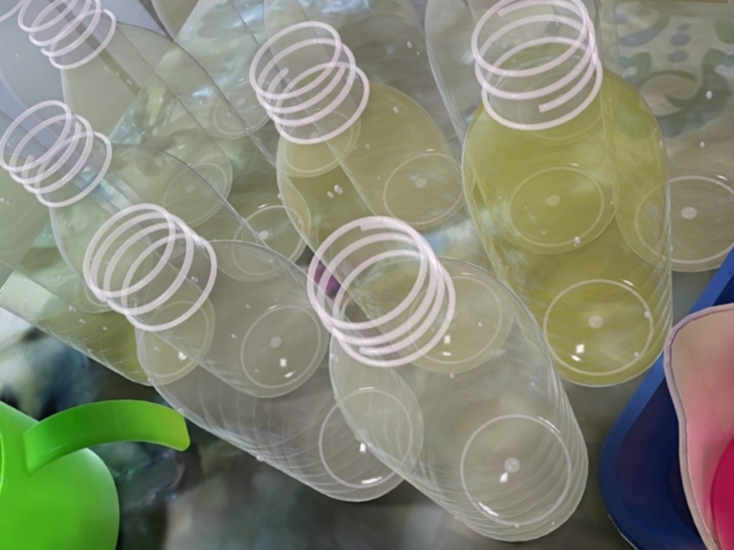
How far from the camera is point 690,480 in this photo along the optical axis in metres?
0.182

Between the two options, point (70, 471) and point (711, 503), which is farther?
point (70, 471)

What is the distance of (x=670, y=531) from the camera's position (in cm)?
25.8

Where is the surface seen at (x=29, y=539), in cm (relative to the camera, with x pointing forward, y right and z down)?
(30.0, -14.1, 11.1)

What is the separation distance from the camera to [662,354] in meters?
0.274

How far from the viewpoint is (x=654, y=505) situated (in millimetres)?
266

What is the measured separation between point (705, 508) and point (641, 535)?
2.3 centimetres

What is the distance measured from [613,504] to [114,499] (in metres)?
0.243

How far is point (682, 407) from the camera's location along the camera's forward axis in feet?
0.626

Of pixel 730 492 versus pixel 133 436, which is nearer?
pixel 730 492

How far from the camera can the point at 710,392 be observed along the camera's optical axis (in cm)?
22.3

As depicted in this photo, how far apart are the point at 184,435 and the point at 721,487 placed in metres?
0.227

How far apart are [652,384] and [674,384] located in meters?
0.080

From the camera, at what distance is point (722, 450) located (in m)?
0.252

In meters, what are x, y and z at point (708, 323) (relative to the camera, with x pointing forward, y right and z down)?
(0.203, 0.097, 0.014)

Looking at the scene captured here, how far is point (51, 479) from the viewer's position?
0.319 m

